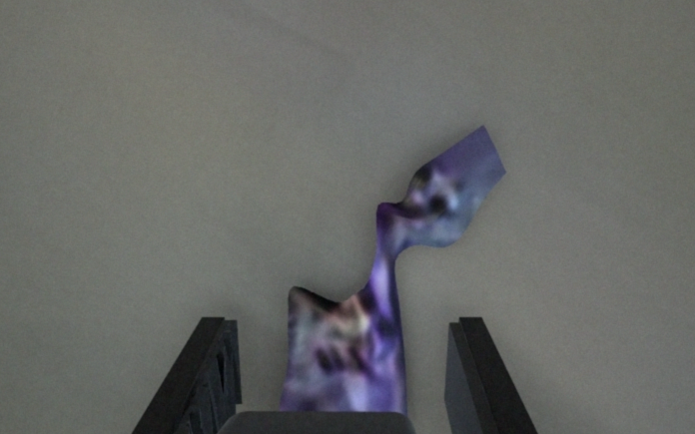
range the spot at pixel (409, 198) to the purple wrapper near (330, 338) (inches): 2.1
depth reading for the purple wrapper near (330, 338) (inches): 6.4
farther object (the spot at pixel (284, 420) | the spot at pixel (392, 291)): spot at pixel (392, 291)
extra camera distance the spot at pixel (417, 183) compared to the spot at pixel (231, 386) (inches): 1.1
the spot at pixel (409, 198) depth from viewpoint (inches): 6.8
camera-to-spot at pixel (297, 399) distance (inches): 6.6
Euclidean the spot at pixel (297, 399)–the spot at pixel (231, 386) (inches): 1.1
